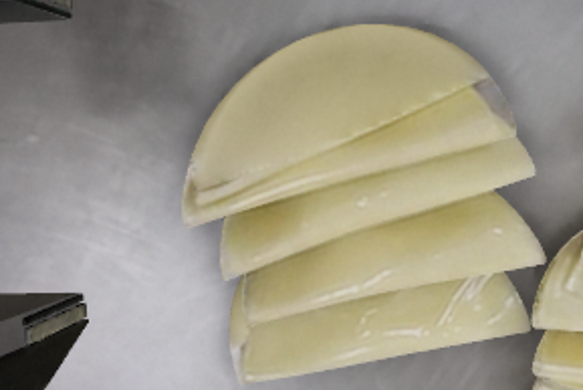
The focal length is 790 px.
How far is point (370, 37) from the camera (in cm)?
23.0
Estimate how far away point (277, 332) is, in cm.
24.0
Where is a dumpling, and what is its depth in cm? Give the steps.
Location: (394, 106)
Edges: (196, 146), (481, 66)
Size in the image = √((481 − 196)² + (146 − 66)²) = 296 px
True size ≈ 8.5 cm
Depth = focal length × true size ÷ size in the image = 790 × 8.5 ÷ 296 = 22.7 cm
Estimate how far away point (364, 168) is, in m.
0.219
